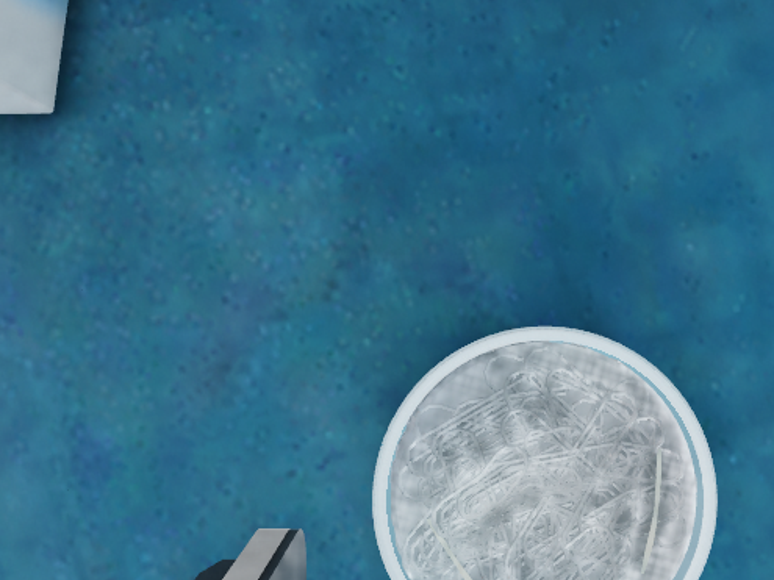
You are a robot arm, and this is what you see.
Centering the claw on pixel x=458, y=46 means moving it two centimetres left and ten centimetres up.
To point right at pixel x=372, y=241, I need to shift four centimetres left and five centimetres up.
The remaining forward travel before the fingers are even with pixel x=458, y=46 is six centimetres.
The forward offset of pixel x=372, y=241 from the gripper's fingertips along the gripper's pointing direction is five centimetres.
